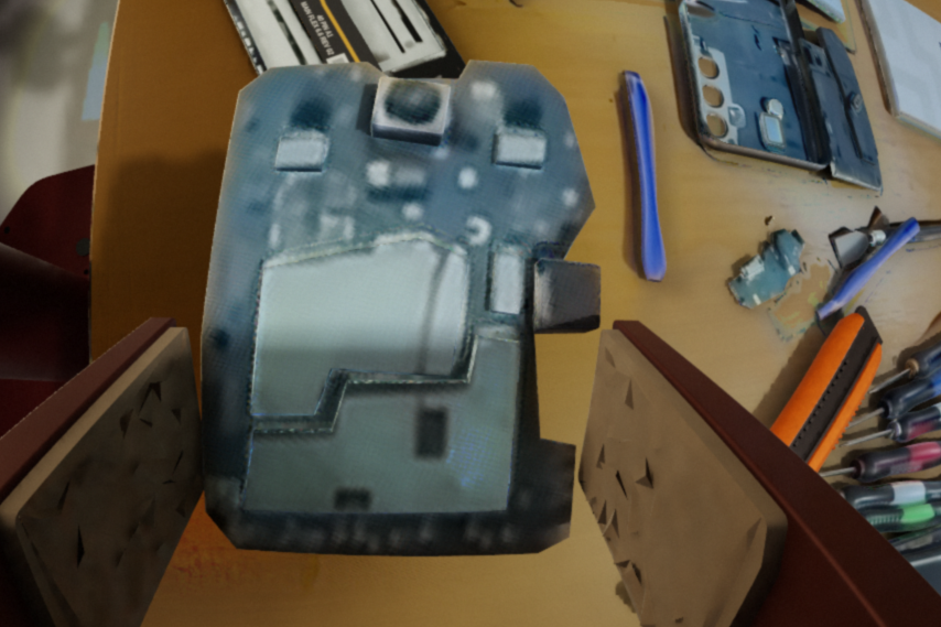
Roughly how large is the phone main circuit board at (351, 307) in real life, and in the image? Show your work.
True size ≈ 5.2 cm
Endpoints: (204, 307), (600, 307)
Size in pixels = 600 − 204 = 396 px
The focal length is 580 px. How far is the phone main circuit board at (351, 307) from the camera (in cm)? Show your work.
Depth = focal length × true size / size in pixels = 580 × 5.2 / 396 = 7.6 cm
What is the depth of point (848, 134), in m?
0.206
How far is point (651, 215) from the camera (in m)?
0.200
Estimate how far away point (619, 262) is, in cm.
20.5
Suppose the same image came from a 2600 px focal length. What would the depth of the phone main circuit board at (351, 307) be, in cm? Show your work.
Depth = focal length × true size / size in pixels = 2600 × 5.2 / 396 = 34.1 cm
